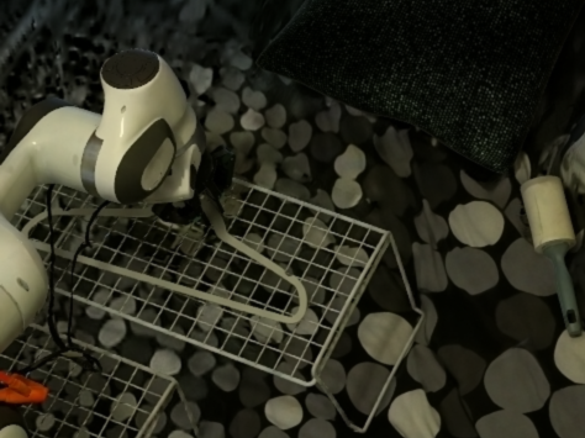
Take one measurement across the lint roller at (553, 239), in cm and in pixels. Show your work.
True span: about 23.6 cm
Edge pixels: (538, 177), (577, 333)
Apparent span = sqrt((577 - 538)^2 + (333 - 177)^2) = 161 px
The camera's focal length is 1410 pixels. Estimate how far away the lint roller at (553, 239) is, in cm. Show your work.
Distance = focal length * true span / apparent span = 1410 * 23.6 / 161 = 206.7 cm
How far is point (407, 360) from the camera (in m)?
2.043
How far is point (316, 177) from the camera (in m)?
2.191
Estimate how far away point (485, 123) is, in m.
2.098
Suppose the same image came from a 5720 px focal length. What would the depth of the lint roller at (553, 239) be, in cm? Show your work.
Distance = focal length * true span / apparent span = 5720 * 23.6 / 161 = 838.5 cm
